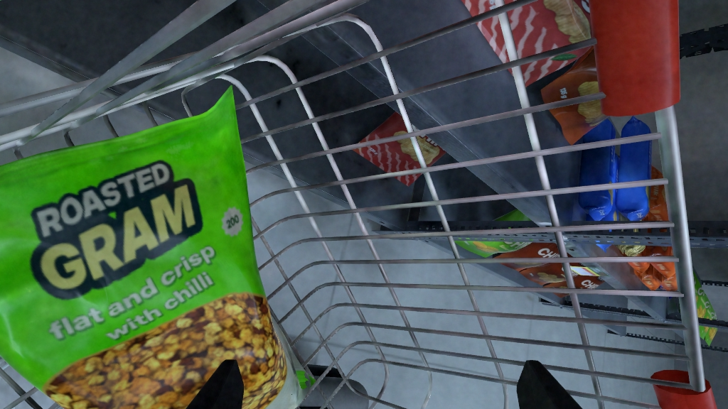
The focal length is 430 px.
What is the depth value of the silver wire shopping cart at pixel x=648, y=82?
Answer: ~168 mm
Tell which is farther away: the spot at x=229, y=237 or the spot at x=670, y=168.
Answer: the spot at x=229, y=237
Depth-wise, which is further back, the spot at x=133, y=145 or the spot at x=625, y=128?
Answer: the spot at x=625, y=128
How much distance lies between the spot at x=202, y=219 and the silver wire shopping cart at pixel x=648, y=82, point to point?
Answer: ~227 mm
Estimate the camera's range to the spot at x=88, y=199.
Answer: ~218 mm
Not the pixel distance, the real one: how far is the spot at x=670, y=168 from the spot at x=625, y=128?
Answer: ~870 mm
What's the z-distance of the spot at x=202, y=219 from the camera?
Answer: ~249 mm
